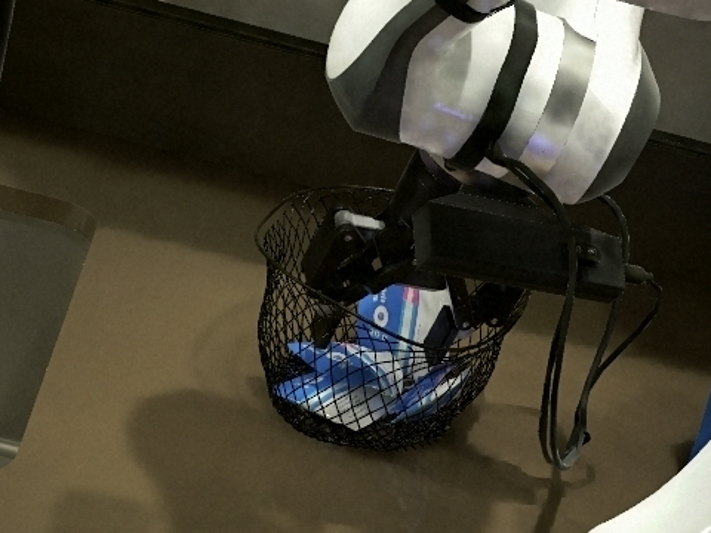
Q1. Which has the larger distance to the camera, the spot at (52, 255) or the spot at (76, 443)? Format: JSON
A1. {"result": "spot at (52, 255)"}

Q2. Which has the larger distance to the camera, the spot at (68, 443) or the spot at (19, 6)? Format: JSON
A2. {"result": "spot at (19, 6)"}

Q3. how far is the spot at (52, 255) from the black wire basket located at (436, 427) in real life
Answer in metres. Format: JSON
A3. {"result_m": 0.37}

Q4. what depth is the black wire basket located at (436, 427) at
Answer in metres. Format: JSON
A4. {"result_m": 1.56}

Q5. distance from camera to the spot at (415, 298) in metres? Format: JSON
A5. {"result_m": 1.63}

Q6. How far away does the spot at (243, 490) sit from the point where this was shot in metres? Format: JSON
A6. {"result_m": 1.47}

Q7. From this vantage point, how far off is the spot at (212, 385) in metres? Format: JSON
A7. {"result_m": 1.57}

